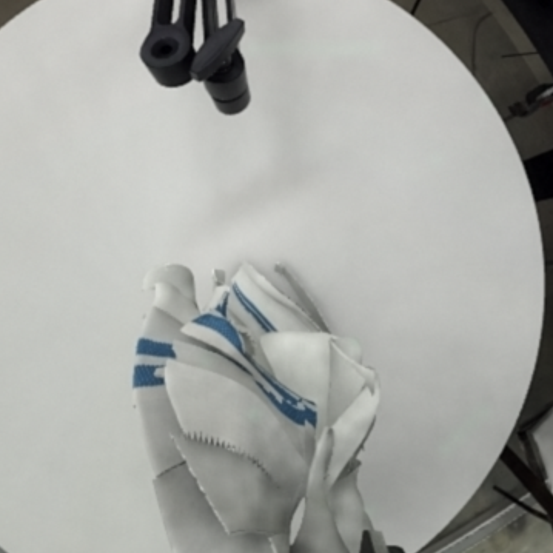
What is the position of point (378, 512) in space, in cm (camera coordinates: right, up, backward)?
(12.2, -27.6, -43.5)

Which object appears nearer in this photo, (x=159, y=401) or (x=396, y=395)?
(x=159, y=401)

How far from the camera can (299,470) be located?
5.15 inches

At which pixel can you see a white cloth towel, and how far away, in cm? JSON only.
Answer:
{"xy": [298, 384], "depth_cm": 22.1}

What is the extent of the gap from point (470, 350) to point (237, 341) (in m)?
0.357

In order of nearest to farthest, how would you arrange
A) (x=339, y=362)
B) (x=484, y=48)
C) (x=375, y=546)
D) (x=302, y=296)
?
(x=375, y=546) → (x=339, y=362) → (x=302, y=296) → (x=484, y=48)

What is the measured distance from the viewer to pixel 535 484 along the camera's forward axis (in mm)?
684

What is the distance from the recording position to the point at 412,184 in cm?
42.8

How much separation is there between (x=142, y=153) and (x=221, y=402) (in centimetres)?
37.9

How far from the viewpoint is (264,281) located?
1.338 feet

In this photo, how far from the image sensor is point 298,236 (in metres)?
0.430

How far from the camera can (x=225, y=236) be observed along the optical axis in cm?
43.1

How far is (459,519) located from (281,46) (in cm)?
143.2

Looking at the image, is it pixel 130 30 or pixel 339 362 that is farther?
pixel 130 30

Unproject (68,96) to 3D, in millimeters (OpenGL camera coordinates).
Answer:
(-238, 222, -429)

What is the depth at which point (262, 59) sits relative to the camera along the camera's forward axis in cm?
42.7

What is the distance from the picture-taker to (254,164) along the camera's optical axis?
1.409ft

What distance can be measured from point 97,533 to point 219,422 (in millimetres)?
484
